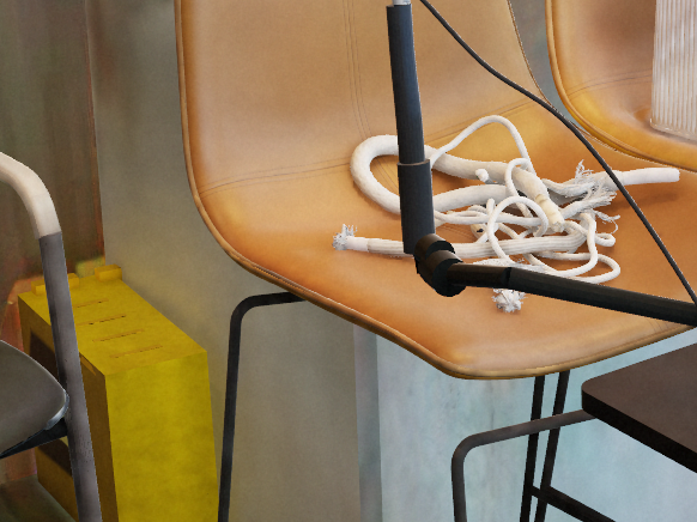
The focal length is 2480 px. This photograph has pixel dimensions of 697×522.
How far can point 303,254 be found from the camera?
2215 millimetres

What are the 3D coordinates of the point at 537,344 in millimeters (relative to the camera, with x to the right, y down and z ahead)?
(156, 69, 2048)

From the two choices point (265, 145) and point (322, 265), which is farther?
point (265, 145)

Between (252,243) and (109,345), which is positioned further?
(109,345)

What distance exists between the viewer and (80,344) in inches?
122.76

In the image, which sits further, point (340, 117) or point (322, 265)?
point (340, 117)

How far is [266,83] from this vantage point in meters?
2.33

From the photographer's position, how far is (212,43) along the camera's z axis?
2278mm

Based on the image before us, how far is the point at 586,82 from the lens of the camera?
2.49 metres

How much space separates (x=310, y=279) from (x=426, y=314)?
0.13 meters

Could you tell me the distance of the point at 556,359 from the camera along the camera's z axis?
2047 millimetres

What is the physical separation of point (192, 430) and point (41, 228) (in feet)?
1.93

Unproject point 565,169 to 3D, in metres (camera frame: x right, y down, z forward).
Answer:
(0.210, -0.089, 2.405)

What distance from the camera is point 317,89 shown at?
7.774 feet

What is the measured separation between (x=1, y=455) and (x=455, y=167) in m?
0.57

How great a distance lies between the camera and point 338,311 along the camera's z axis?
2109 millimetres

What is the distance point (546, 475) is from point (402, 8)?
3.245 feet

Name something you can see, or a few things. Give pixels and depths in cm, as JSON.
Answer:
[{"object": "grey armchair", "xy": [26, 393], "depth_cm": 258.4}, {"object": "white cord", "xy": [597, 187], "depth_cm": 229.5}, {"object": "thick white rope", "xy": [389, 204], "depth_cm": 234.4}]
